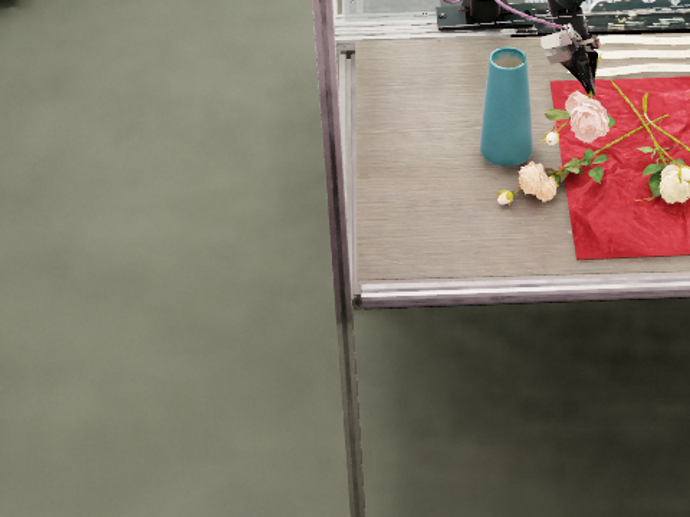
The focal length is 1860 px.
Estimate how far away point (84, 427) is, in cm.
407.4
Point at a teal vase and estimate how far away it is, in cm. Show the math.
Position in the image: (511, 94)
Opposite edges: (506, 47), (506, 166)
Span in the image = 166 - 47 = 119 px
Actual span ≈ 23.0 cm
Distance = focal length × actual span / span in the image = 1860 × 23.0 / 119 = 359.5 cm
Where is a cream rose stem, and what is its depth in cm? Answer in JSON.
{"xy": [689, 181], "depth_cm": 337.4}
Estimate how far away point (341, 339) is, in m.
3.369
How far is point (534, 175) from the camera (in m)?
3.424
